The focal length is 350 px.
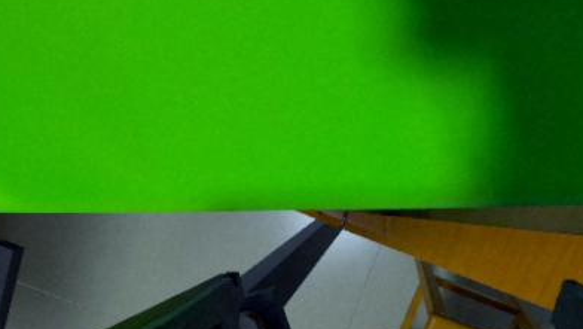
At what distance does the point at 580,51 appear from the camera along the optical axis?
0.061m

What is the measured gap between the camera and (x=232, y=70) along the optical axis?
0.264 ft

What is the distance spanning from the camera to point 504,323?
888 mm

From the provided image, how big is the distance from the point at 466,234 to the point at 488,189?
0.727 feet

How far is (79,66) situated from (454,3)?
0.250ft

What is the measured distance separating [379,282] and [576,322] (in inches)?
40.37

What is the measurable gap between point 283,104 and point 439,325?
2.008 feet

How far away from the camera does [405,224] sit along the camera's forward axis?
0.277 meters

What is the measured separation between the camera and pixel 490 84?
6.7cm

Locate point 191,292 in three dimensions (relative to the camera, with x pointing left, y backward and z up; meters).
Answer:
(0.021, -0.092, -0.032)

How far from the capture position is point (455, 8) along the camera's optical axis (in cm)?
6.5

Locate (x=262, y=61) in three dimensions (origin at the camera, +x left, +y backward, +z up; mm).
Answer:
(3, -78, 20)

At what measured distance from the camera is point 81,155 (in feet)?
0.321

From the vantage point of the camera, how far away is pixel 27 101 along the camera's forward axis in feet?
0.312

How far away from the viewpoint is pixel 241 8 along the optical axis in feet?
0.249

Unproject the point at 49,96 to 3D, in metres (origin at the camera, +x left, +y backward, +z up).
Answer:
(0.046, -0.093, 0.013)
